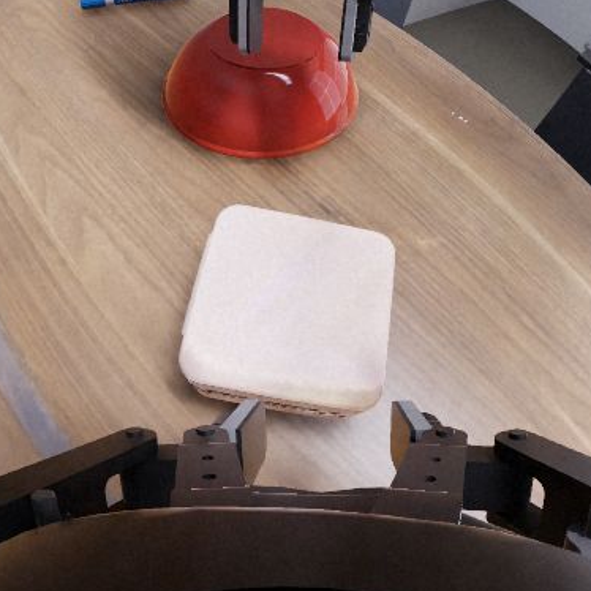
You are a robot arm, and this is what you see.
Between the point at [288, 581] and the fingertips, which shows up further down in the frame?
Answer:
The point at [288, 581].
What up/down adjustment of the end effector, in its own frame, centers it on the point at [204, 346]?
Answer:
Up 2.4 cm.
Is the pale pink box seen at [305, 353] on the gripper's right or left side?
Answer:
Left.
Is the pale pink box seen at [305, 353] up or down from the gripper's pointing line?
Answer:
Up.
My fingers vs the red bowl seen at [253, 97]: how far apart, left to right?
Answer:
Left 5.3 cm.
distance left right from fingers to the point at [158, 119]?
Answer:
Left 13.6 cm.
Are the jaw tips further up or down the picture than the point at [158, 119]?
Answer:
Down.
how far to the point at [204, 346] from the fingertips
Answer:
7.7 cm.
